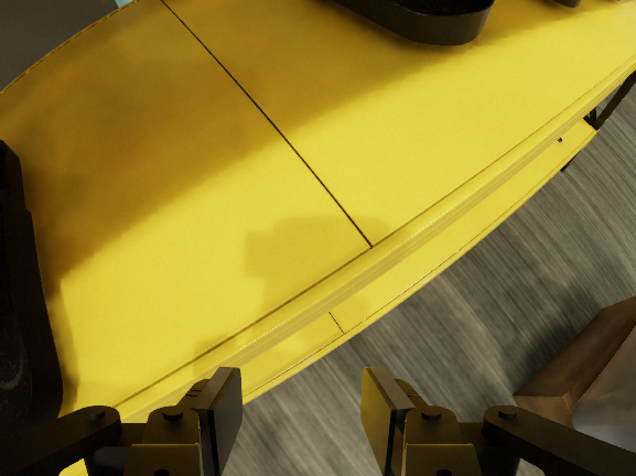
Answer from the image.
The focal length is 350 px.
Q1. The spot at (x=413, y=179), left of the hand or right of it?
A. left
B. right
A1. B. right

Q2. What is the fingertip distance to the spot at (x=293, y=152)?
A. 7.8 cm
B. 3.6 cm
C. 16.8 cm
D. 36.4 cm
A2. C. 16.8 cm

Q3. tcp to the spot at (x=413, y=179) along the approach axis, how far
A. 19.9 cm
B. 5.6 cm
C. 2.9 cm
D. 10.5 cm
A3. D. 10.5 cm

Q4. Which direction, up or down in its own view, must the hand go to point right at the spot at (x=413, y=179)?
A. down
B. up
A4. B. up

